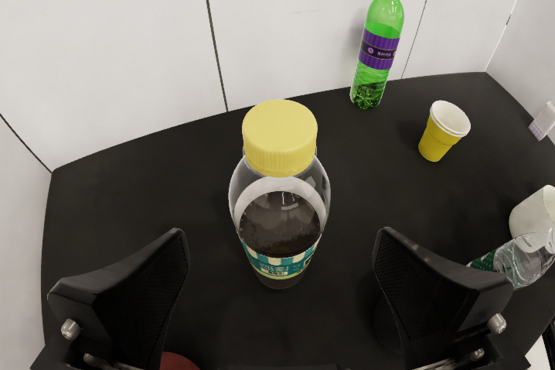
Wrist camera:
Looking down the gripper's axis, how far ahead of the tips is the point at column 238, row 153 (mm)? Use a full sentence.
Measured along the approach axis, the fingertips are short of the point at column 238, row 153 by 284 millimetres.
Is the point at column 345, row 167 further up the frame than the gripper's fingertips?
Yes.
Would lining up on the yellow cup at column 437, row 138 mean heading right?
yes
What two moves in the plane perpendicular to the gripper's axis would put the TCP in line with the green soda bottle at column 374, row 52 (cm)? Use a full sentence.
In the end effector's frame, pointing the fingers straight at the green soda bottle at column 374, row 52 calls for a shift of 15.0 centimetres to the right and 14.1 centimetres up.
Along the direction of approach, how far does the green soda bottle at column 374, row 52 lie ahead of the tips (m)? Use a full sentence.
In the pointing direction, the distance still to close between the jaws and the green soda bottle at column 374, row 52 is 0.289 metres.
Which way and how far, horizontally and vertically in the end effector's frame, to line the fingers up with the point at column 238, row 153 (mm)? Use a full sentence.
In the gripper's own frame, pointing the fingers straight at the point at column 238, row 153 calls for a shift of 65 millimetres to the left and 25 millimetres down.
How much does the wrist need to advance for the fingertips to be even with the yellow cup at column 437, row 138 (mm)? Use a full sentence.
Ignoring sideways offset, the yellow cup at column 437, row 138 is ahead of the fingertips along the gripper's pointing direction by 240 millimetres.
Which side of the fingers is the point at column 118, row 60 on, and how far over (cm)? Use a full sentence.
To be in line with the point at column 118, row 60, the fingertips should slide 23.5 centimetres to the left.
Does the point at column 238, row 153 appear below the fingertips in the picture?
No.
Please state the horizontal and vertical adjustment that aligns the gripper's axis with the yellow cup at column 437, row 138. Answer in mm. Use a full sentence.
The alignment correction needed for the yellow cup at column 437, row 138 in the gripper frame is 247 millimetres to the right and 14 millimetres up.
